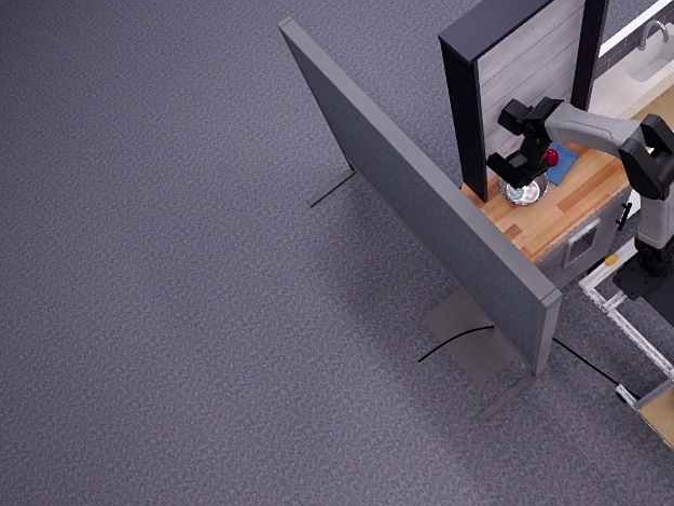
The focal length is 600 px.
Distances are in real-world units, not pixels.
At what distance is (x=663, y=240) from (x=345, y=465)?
1239 mm

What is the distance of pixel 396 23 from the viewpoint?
2578 mm

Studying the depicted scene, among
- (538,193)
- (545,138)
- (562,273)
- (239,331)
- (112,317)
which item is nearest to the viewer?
(545,138)

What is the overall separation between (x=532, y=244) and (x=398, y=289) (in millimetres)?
750

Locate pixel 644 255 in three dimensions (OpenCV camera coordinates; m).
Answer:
(0.663, 0.005, 1.267)

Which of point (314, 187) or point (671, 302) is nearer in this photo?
point (671, 302)

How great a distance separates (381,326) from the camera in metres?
2.112

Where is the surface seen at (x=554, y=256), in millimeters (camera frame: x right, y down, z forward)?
(588, 8, 1597)

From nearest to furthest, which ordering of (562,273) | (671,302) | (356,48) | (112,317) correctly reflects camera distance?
(671,302)
(562,273)
(112,317)
(356,48)

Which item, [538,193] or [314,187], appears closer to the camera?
[538,193]

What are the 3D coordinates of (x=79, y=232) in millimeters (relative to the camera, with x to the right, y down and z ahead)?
(-1102, -90, 2624)

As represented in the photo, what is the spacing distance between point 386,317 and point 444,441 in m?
0.455

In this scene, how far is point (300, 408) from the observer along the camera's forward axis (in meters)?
2.087

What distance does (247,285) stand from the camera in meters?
2.313

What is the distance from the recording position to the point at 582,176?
1482 mm

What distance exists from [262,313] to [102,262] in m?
0.768

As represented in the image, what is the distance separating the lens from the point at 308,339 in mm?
2168

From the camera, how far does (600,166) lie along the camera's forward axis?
1479mm

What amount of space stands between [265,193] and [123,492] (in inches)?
47.23

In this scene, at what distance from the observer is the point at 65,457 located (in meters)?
2.260

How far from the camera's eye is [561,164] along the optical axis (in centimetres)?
149.9

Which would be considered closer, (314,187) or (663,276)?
(663,276)

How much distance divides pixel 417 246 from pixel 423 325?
29.4 centimetres
